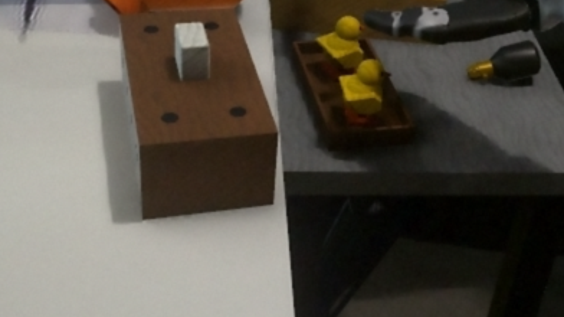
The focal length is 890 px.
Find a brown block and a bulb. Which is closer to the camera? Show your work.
Brown block: pixel (192, 95), depth ~ 48.6 cm
Bulb: pixel (520, 58), depth ~ 71.7 cm
Depths: 48.6 < 71.7
Answer: brown block
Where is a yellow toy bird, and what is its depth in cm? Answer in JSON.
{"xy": [343, 45], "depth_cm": 68.6}
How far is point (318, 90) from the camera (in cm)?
69.0
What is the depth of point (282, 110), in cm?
67.2
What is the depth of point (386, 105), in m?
0.68
